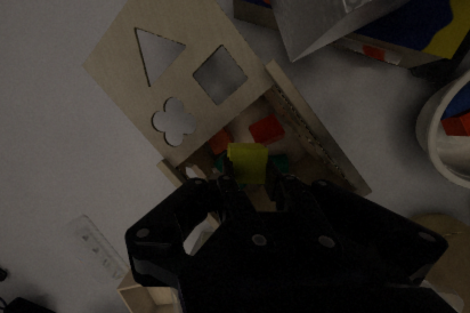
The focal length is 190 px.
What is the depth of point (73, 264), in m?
0.47
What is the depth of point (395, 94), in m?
0.25
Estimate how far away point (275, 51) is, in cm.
26.2
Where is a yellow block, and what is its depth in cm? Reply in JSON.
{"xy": [251, 166], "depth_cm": 15.4}
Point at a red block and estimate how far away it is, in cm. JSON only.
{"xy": [265, 126], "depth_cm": 25.3}
